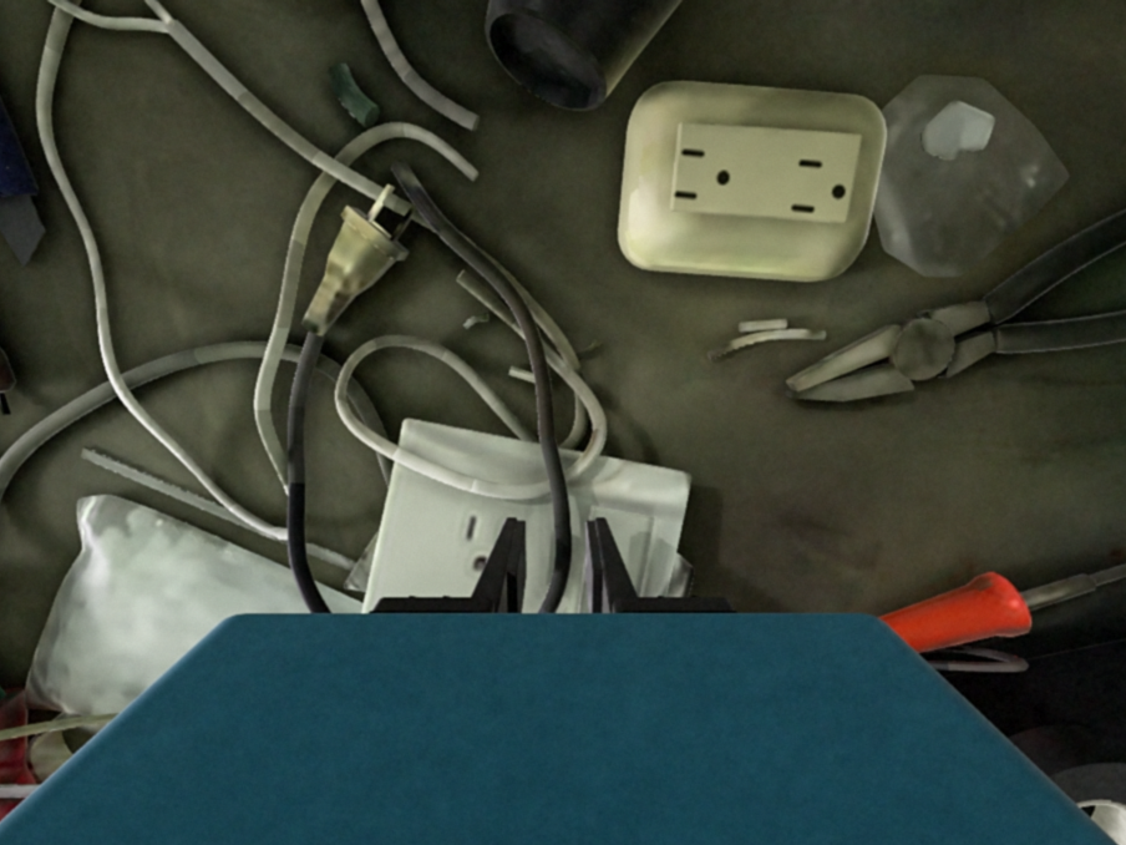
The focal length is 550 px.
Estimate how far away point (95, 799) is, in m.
0.069
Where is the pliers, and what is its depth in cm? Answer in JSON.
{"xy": [928, 354], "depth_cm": 22.7}
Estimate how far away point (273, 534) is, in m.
0.250
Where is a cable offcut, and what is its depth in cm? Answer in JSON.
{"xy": [353, 95], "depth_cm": 20.7}
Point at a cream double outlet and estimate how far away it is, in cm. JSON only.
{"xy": [699, 173], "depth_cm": 19.2}
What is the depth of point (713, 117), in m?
0.189
